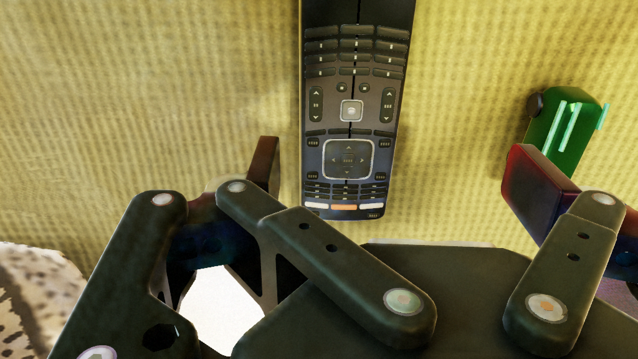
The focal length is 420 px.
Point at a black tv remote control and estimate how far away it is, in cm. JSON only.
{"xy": [349, 114], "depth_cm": 20.8}
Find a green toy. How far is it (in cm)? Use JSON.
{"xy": [580, 115], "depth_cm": 20.1}
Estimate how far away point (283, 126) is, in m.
0.234
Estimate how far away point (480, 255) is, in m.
0.095
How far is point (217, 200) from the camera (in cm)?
11.0
